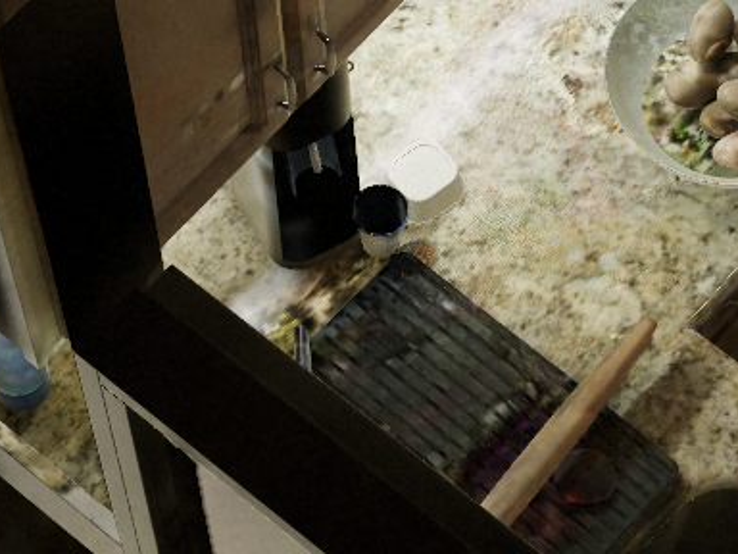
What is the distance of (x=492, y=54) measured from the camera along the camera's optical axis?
407.9 cm

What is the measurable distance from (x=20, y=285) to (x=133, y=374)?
1.521 ft

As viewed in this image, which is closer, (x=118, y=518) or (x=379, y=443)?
(x=379, y=443)

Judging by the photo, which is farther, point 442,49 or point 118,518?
point 442,49

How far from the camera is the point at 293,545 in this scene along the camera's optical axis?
9.504 feet

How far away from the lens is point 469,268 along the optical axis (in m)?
3.95

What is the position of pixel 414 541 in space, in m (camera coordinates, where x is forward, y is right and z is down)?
(2.721, 0.036, 0.210)

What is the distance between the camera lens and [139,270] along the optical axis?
2815 mm

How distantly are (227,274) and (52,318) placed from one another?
0.64 meters

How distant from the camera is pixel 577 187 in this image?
13.112ft

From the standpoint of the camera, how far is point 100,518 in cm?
371.0

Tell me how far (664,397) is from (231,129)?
2.417 feet

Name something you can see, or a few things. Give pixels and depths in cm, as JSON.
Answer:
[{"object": "wooden rod", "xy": [508, 489], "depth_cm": 377.2}, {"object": "small white tub", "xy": [442, 172], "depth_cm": 396.5}, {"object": "tapered container", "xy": [381, 235], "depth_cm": 387.7}]

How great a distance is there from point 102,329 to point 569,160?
1297mm

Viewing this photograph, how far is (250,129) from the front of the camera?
3.41 meters

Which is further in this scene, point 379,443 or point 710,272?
point 710,272

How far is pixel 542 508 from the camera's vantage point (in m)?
3.81

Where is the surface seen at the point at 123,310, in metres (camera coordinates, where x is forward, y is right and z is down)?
(2.819, -0.202, 0.028)
